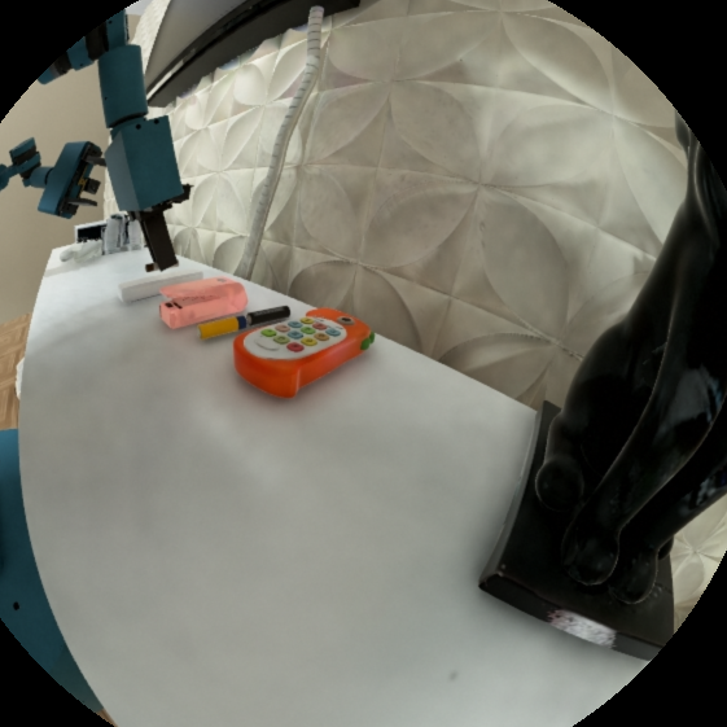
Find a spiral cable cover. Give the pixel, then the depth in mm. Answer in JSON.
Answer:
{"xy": [263, 213], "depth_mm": 405}

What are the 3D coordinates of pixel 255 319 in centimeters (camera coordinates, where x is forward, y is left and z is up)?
(27.6, 10.7, 4.5)

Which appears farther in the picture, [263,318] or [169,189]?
[263,318]

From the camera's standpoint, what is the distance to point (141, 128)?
0.443 feet

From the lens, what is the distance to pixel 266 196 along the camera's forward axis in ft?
1.275

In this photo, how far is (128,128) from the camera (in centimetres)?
12.6

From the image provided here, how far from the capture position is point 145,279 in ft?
1.019

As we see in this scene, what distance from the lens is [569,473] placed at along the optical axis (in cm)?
11.6

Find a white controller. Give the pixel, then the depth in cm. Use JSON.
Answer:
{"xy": [80, 252], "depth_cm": 44.3}

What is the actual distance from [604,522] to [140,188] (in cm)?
38.2

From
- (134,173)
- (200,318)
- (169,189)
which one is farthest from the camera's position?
(200,318)

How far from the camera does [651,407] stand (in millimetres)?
77

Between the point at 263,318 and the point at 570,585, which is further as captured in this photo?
the point at 263,318

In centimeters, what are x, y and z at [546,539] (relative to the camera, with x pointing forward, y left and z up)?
(10.4, -9.0, -8.4)

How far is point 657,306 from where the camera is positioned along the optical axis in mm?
85

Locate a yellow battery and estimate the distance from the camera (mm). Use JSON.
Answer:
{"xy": [205, 332], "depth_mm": 234}

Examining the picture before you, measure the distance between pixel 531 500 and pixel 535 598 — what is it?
5.5cm

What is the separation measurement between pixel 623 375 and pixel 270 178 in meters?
0.481

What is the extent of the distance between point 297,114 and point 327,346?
0.384 metres

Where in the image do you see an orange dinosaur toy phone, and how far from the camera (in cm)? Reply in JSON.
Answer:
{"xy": [296, 351], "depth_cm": 20.1}

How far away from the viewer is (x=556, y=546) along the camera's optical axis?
0.329ft
